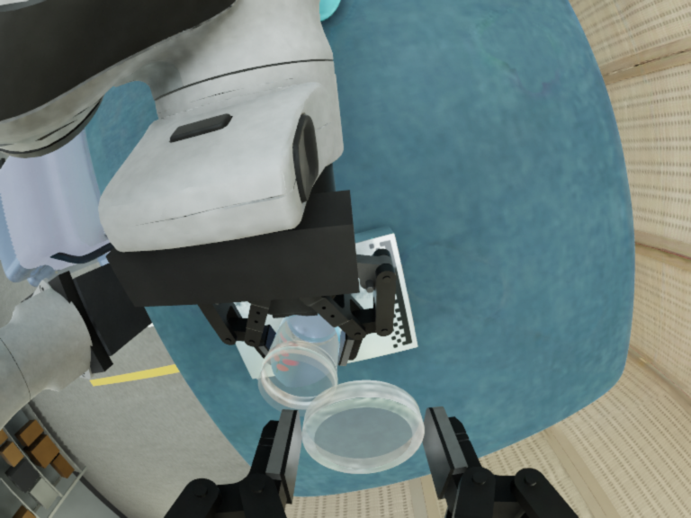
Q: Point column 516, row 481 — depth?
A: 6.7cm.
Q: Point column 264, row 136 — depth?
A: 7.1cm.
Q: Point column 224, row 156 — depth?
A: 6.6cm.
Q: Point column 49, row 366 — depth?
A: 25.2cm.
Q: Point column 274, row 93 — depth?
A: 9.2cm.
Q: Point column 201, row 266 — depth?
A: 8.8cm.
